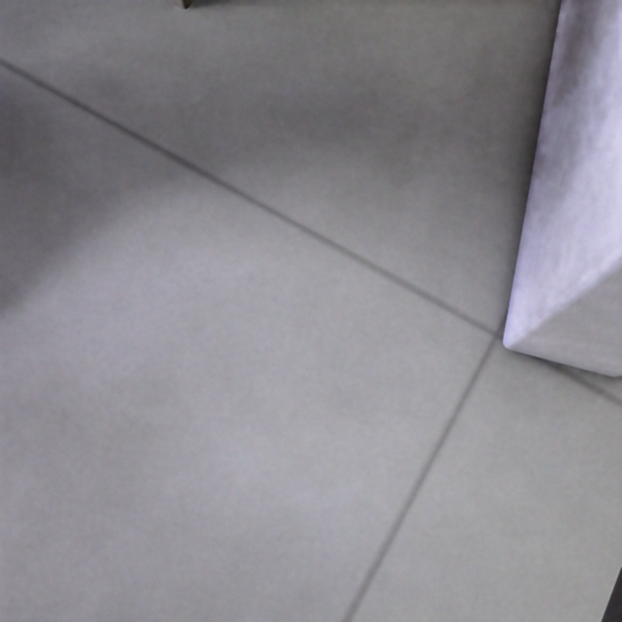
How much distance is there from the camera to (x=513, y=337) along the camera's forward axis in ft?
1.341

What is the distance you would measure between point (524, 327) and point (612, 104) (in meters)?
0.132

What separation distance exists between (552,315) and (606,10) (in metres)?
0.173

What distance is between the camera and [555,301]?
0.336m

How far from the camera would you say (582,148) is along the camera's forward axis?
34.8 cm

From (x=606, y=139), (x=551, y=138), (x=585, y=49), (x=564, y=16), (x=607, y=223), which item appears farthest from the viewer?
(x=564, y=16)

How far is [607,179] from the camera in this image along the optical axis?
0.971 feet

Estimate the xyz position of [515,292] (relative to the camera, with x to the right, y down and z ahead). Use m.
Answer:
(0.133, -0.012, 0.427)

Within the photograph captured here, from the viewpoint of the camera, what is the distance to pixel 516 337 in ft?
1.328

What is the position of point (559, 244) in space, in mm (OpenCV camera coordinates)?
(133, -35, 351)

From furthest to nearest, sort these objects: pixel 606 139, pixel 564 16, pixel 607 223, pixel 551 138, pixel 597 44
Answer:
pixel 564 16 → pixel 551 138 → pixel 597 44 → pixel 606 139 → pixel 607 223

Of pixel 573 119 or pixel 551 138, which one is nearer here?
pixel 573 119

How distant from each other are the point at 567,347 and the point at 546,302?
5.7cm

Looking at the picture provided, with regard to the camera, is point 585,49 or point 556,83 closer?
point 585,49

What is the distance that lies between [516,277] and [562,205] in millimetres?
81

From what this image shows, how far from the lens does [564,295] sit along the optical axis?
32.3 centimetres

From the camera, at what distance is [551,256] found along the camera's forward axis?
360 mm

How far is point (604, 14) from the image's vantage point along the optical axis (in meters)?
0.365

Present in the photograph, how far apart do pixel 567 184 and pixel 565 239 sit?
1.58 inches

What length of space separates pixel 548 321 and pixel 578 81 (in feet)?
0.488

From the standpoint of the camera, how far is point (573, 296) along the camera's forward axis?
1.035ft

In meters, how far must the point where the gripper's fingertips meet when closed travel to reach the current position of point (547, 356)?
0.371

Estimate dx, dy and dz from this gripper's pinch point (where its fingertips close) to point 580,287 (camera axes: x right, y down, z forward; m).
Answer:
(0.134, -0.038, 0.218)

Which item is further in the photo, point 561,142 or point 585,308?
point 561,142

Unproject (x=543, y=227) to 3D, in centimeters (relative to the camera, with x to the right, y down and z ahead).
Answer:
(14.0, -5.1, 39.5)
